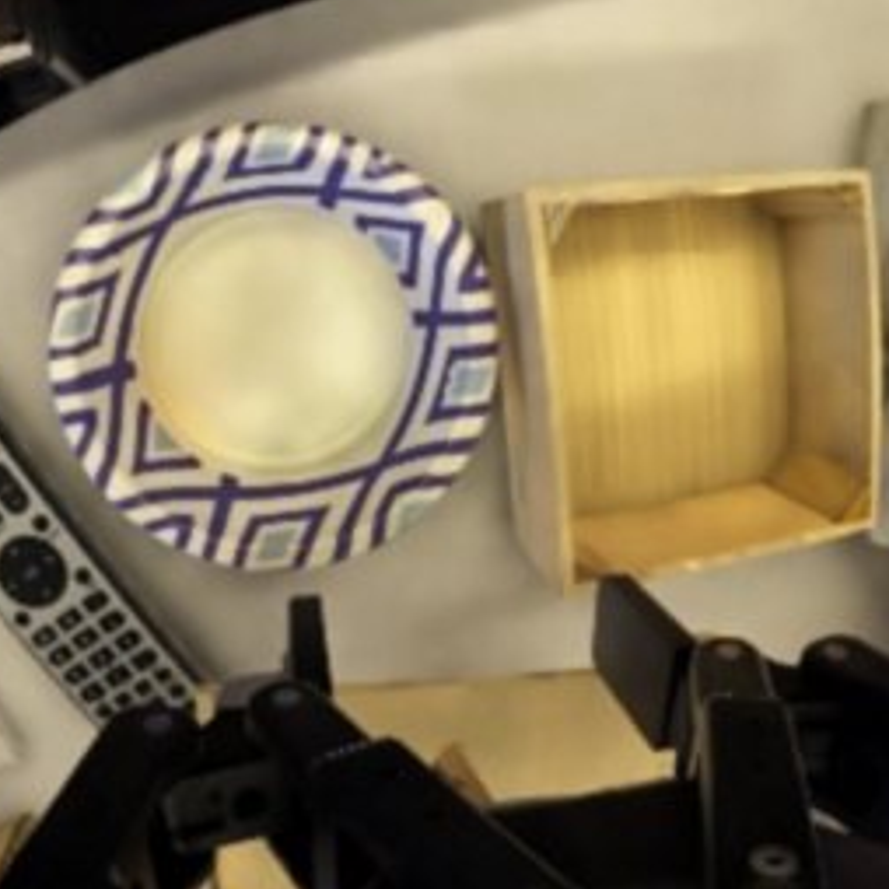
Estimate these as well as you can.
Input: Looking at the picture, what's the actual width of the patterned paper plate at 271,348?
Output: approx. 149 mm
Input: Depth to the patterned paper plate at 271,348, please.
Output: approx. 295 mm
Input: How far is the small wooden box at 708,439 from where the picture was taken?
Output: approx. 313 mm
